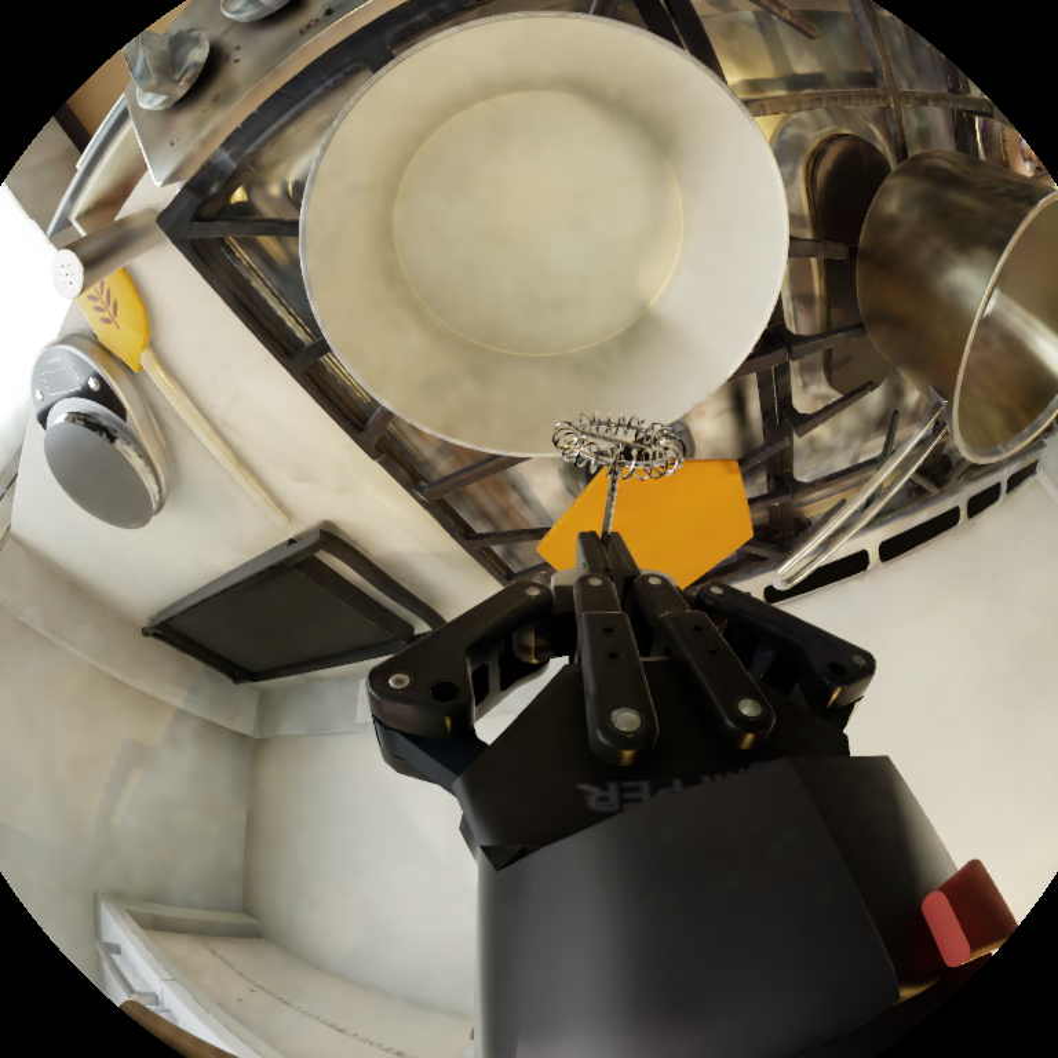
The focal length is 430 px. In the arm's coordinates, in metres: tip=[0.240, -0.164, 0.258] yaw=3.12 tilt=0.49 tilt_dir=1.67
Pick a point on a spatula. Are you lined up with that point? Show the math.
Spatula: at (109, 306)
Going straight down, the gripper lands at: (548, 337)
Gap right in the image ≈ -0.322 m
Gap up in the image ≈ 0.088 m
Image right, in the arm's axes = (cos(yaw), sin(yaw)) = (cos(3.12), sin(3.12)) = (-1.000, 0.022)
Image up, in the arm's axes = (-sin(yaw), cos(yaw)) = (-0.022, -1.000)
Move = gap right * image right + gap up * image up = -0.322 * (-1.000, 0.022) + 0.088 * (-0.022, -1.000) = (0.320, -0.095) m
Goal = tip + move = (0.240, -0.164) + (0.320, -0.095) = (0.560, -0.259) m
Length of the move = sqrt(0.320^2 + (-0.095)^2) = 0.334 m
Lined up (within 0.02 m)? 0.334 >= 0.02, so no
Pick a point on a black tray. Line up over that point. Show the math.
Black tray: at (296, 601)
Going straight down, the gripper lands at: (548, 337)
Gap right in the image ≈ -0.279 m
Gap up in the image ≈ -0.285 m
Image right, in the arm's axes = (cos(yaw), sin(yaw)) = (cos(3.12), sin(3.12)) = (-1.000, 0.022)
Image up, in the arm's axes = (-sin(yaw), cos(yaw)) = (-0.022, -1.000)
Move = gap right * image right + gap up * image up = -0.279 * (-1.000, 0.022) + (-0.285) * (-0.022, -1.000) = (0.285, 0.279) m
Goal = tip + move = (0.240, -0.164) + (0.285, 0.279) = (0.525, 0.115) m
Length of the move = sqrt(0.285^2 + 0.279^2) = 0.399 m
Lined up already (within 0.02 m)? 0.399 >= 0.02, so no
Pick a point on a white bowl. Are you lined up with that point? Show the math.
White bowl: at (474, 170)
Going straight down, the gripper lands at: (548, 337)
Gap right in the image ≈ -0.049 m
Gap up in the image ≈ 0.125 m
Image right, in the arm's axes = (cos(yaw), sin(yaw)) = (cos(3.12), sin(3.12)) = (-1.000, 0.022)
Image up, in the arm's axes = (-sin(yaw), cos(yaw)) = (-0.022, -1.000)
Move = gap right * image right + gap up * image up = -0.049 * (-1.000, 0.022) + 0.125 * (-0.022, -1.000) = (0.046, -0.126) m
Goal = tip + move = (0.240, -0.164) + (0.046, -0.126) = (0.286, -0.290) m
Length of the move = sqrt(0.046^2 + (-0.126)^2) = 0.134 m
Lined up (within 0.02 m)? 0.134 >= 0.02, so no
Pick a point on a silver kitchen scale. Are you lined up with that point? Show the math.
Silver kitchen scale: at (124, 455)
Going straight down, the gripper lands at: (548, 337)
Gap right in the image ≈ -0.347 m
Gap up in the image ≈ -0.028 m
Image right, in the arm's axes = (cos(yaw), sin(yaw)) = (cos(3.12), sin(3.12)) = (-1.000, 0.022)
Image up, in the arm's axes = (-sin(yaw), cos(yaw)) = (-0.022, -1.000)
Move = gap right * image right + gap up * image up = -0.347 * (-1.000, 0.022) + (-0.028) * (-0.022, -1.000) = (0.348, 0.020) m
Goal = tip + move = (0.240, -0.164) + (0.348, 0.020) = (0.588, -0.144) m
Length of the move = sqrt(0.348^2 + 0.020^2) = 0.349 m
Lined up (within 0.02 m)? 0.349 >= 0.02, so no
